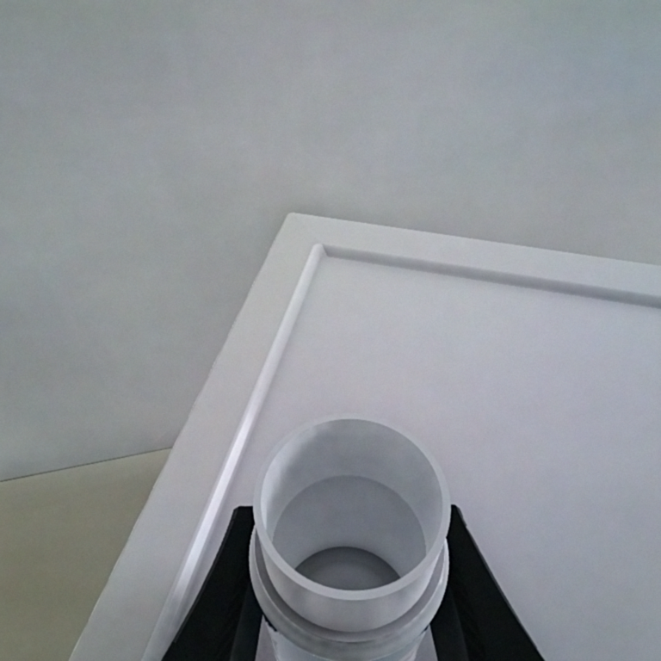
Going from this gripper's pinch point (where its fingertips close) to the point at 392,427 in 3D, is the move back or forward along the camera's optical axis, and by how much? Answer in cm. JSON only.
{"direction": "back", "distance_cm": 3.0}

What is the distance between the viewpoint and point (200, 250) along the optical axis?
0.305 m

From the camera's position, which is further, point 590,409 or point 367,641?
point 590,409

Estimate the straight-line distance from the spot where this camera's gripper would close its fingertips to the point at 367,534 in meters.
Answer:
0.014

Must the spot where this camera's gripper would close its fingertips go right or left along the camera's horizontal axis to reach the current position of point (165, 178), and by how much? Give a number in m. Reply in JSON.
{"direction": "left", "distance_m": 0.084}

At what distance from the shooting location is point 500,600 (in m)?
0.097

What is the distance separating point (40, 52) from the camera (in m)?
0.217

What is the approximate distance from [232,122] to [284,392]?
13.5 cm

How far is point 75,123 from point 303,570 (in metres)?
0.209

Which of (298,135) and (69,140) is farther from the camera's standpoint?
(298,135)

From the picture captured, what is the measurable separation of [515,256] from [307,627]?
191mm

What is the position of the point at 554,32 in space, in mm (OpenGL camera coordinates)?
(105, 139, -257)

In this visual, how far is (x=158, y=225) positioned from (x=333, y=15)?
132 mm

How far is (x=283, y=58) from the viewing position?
0.239 metres

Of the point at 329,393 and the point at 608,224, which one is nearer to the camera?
the point at 329,393

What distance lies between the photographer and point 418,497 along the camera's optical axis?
0.100 metres

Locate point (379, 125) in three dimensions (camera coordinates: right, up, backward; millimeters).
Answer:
(24, 102, -272)

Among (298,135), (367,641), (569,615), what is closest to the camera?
(367,641)

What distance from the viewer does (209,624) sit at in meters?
0.093

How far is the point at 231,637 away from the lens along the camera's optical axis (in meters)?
0.092

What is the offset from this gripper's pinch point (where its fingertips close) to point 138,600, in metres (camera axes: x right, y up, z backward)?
(-0.056, -0.028, -0.025)

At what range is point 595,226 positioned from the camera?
36.2 cm

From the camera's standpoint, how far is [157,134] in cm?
25.1

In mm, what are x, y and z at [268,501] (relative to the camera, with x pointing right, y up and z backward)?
(-10, -29, -94)

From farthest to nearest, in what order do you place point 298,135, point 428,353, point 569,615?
point 298,135 > point 428,353 > point 569,615

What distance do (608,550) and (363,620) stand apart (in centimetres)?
10.9

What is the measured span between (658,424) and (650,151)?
0.209 m
